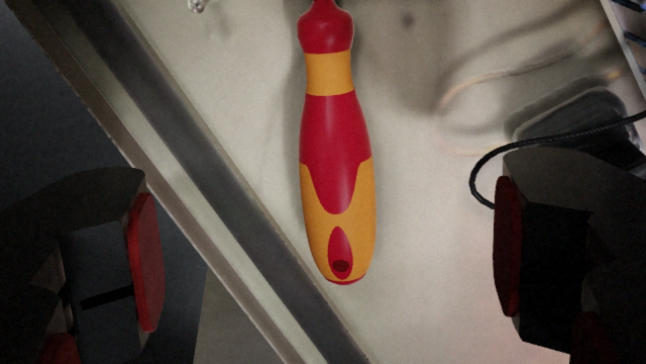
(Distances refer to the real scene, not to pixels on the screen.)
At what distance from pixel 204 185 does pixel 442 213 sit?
0.097 m

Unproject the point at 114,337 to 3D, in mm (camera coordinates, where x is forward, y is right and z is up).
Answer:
(167, -52, -39)

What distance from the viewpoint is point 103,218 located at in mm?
161

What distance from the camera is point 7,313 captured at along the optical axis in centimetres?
11.6

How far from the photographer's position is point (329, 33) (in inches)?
8.84

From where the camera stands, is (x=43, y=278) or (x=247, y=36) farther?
(x=247, y=36)

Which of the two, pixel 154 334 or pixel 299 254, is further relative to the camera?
pixel 154 334

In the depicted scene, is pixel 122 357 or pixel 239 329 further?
pixel 239 329

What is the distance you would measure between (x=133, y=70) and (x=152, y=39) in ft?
0.050

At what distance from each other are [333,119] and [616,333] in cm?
14.4

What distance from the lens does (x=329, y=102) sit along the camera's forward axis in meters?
0.234

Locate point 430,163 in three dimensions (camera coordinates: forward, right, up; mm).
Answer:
(267, 43, 7)

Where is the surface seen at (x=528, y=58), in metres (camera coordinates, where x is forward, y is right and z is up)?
(0.249, 0.076, 0.046)

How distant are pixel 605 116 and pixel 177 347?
77.1 centimetres

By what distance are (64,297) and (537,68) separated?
0.184 meters

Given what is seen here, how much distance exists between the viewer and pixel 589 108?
24.3 centimetres

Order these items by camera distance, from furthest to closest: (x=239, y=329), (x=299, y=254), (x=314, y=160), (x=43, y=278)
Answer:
(x=239, y=329), (x=299, y=254), (x=314, y=160), (x=43, y=278)

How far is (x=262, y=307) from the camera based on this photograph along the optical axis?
29.6 cm

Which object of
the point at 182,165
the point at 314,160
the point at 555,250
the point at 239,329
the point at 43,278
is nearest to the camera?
the point at 43,278

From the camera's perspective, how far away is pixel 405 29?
246mm

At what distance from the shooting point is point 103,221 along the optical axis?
0.159m

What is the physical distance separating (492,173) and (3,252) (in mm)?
186

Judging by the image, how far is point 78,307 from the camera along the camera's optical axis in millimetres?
160
